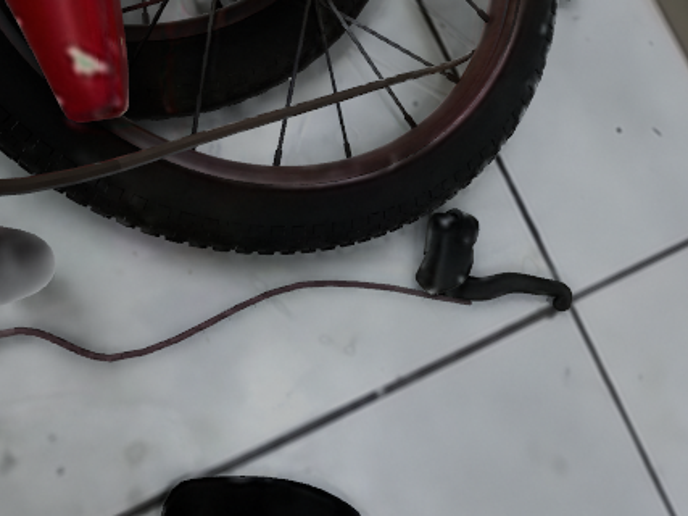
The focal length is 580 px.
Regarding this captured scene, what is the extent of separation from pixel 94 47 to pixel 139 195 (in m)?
0.071

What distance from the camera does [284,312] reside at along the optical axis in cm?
35.4

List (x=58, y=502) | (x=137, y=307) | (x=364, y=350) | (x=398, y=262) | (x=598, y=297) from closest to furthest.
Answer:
1. (x=58, y=502)
2. (x=137, y=307)
3. (x=364, y=350)
4. (x=398, y=262)
5. (x=598, y=297)

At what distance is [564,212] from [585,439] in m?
0.164

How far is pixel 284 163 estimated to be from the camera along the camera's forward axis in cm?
38.0

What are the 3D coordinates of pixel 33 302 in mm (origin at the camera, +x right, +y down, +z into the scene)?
(-168, 24, 316)

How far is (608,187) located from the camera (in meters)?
0.455

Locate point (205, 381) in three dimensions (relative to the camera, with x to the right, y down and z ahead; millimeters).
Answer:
(-79, 70, 330)

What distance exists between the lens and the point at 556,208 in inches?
17.11

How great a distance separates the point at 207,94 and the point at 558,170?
0.269 metres

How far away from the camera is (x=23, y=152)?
27.6 cm

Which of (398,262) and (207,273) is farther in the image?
(398,262)

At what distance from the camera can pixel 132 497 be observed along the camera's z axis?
304mm

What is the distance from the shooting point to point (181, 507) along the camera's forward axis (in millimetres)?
303

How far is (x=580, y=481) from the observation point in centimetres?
38.0

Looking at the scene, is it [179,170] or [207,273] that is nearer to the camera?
[179,170]

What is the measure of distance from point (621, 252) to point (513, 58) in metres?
0.178
